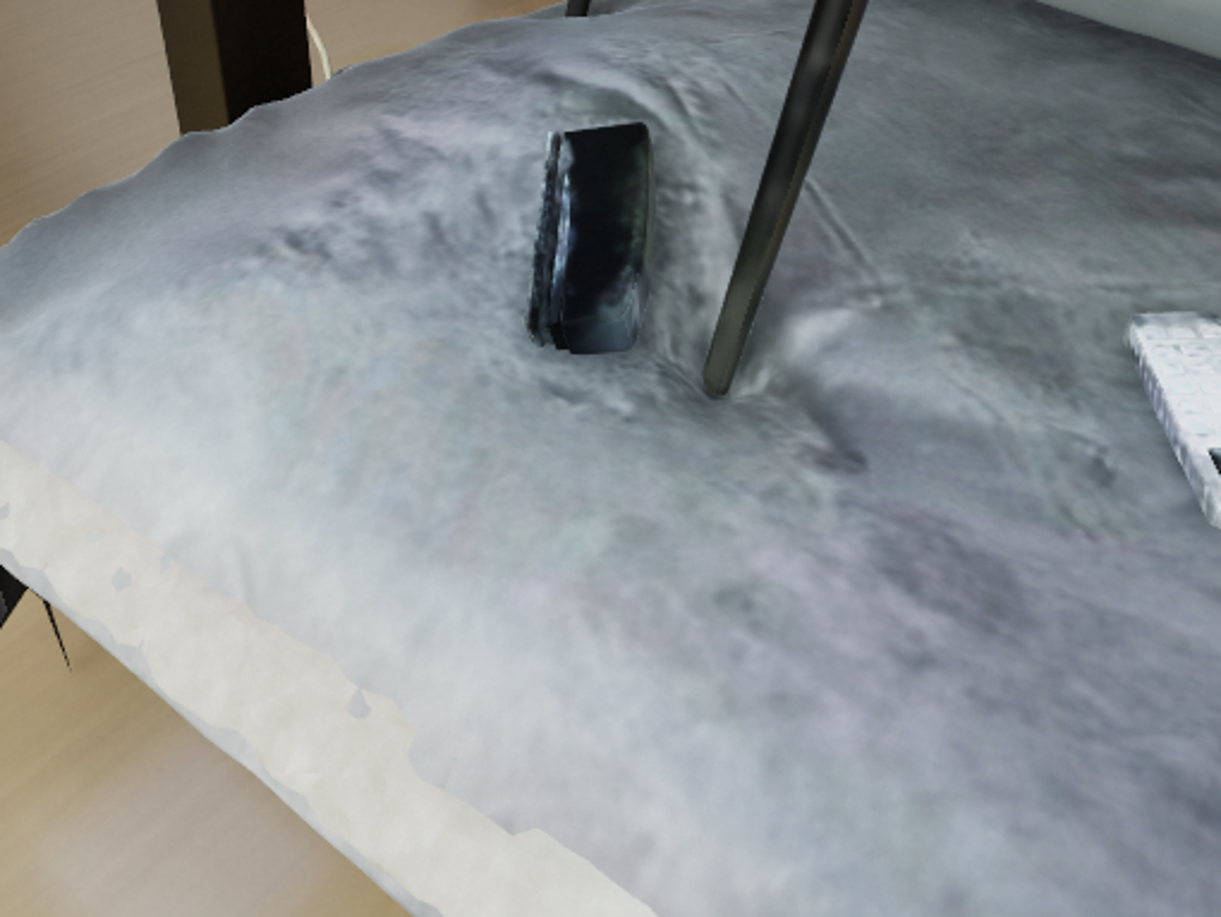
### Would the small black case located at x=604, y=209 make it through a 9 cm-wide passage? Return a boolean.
True

